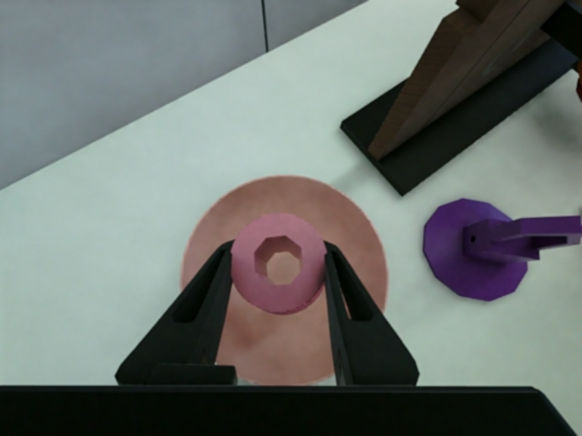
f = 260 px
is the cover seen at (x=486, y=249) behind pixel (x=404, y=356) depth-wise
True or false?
True.
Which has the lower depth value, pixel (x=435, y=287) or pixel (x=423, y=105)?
Pixel (x=423, y=105).
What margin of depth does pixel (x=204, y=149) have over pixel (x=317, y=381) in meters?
0.12 meters.
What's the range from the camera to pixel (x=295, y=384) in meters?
0.16 meters.
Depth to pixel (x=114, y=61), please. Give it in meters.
0.24 meters.
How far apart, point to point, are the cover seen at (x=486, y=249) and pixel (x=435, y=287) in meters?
0.06 meters.
